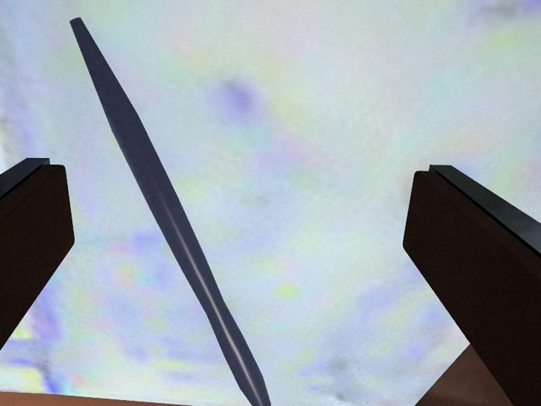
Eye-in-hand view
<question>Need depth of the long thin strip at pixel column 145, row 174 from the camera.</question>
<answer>8.9cm</answer>
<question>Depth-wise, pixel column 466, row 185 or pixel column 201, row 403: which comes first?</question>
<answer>pixel column 466, row 185</answer>
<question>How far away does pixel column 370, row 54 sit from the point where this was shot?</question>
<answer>8.2cm</answer>
